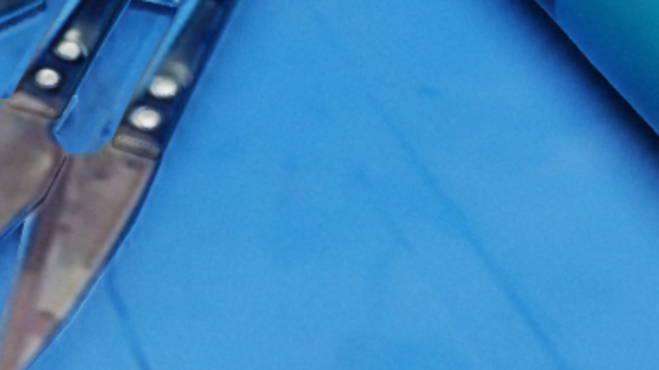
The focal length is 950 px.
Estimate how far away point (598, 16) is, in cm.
14.6
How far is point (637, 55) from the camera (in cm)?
14.0
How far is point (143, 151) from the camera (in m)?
0.135
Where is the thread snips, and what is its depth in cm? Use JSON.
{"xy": [56, 260], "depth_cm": 12.3}
